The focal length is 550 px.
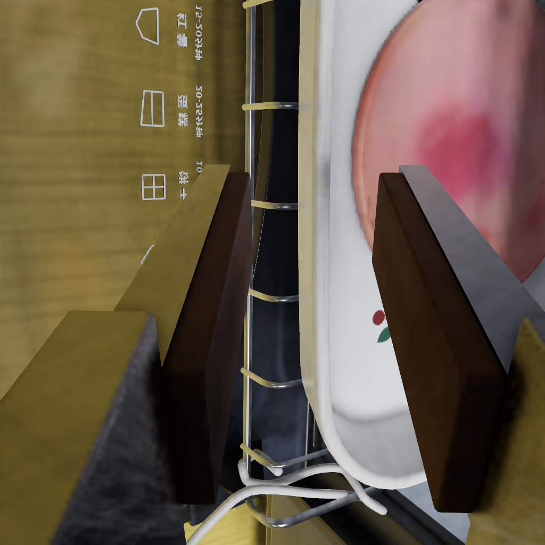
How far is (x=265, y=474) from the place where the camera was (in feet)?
0.594

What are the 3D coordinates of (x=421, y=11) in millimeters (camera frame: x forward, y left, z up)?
(121, -33, 58)

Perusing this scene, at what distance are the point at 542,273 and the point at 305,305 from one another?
9.4cm

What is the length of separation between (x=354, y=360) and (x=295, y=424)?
0.058 meters

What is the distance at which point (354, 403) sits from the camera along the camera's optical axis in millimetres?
140

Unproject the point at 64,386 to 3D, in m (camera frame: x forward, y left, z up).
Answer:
(0.031, 0.012, -0.006)

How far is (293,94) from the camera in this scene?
0.158 meters

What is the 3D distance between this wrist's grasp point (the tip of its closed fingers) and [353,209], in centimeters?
4.6

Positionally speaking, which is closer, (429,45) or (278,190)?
(429,45)

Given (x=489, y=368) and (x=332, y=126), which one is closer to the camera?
(x=489, y=368)

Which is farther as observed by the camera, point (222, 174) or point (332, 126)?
point (332, 126)

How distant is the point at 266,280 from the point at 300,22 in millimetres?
78

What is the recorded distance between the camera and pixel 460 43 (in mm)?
128

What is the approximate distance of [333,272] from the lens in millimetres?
128

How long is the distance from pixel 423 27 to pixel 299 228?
0.053m

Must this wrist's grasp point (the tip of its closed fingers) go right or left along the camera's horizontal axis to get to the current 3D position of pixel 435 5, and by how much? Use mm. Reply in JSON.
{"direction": "right", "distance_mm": 30}

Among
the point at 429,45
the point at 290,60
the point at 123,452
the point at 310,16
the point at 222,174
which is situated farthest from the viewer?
the point at 290,60

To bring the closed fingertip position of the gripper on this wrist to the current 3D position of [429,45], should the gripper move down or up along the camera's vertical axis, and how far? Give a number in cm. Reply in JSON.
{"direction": "up", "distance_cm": 4.3}

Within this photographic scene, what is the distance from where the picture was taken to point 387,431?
0.465 ft

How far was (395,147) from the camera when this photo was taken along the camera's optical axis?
12.5cm

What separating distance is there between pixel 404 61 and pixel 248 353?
0.259ft

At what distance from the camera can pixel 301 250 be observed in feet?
0.383

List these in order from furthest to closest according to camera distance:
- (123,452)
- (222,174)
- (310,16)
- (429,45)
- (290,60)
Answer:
(290,60), (429,45), (310,16), (222,174), (123,452)

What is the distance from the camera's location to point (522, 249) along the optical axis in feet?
0.513

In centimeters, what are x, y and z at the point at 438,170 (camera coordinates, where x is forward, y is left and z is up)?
(13.3, -4.1, 2.5)

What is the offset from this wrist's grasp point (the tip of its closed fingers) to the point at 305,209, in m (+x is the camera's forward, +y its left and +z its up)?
(0.027, 0.000, 0.004)

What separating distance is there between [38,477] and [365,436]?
121 millimetres
